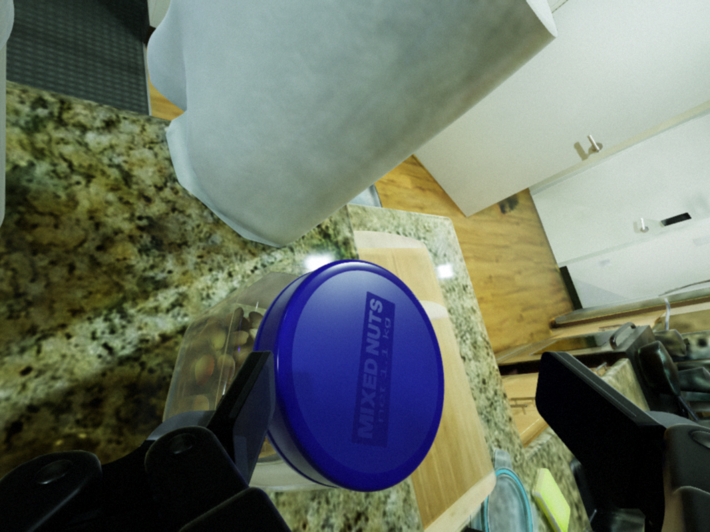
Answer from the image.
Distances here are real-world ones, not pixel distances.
What distance is there between pixel <94, 320> and pixel <369, 475>?
About 22.4 centimetres

What is the distance between pixel <358, 486> and pixel <103, 268>, measured point to point?
About 24.3 centimetres

which of pixel <103, 268> and pixel <406, 16> does the camera see from farther away
Pixel <103, 268>

At what distance from the camera does pixel <94, 320> appear?
About 24.0 centimetres

How far is it from pixel <406, 16> over to pixel <329, 124>?
About 7.5 centimetres

Along the viewing direction, how far away is pixel <358, 486>?
About 14.1 centimetres

What's the z-distance of pixel <424, 346> from the camera?
About 19.7 centimetres

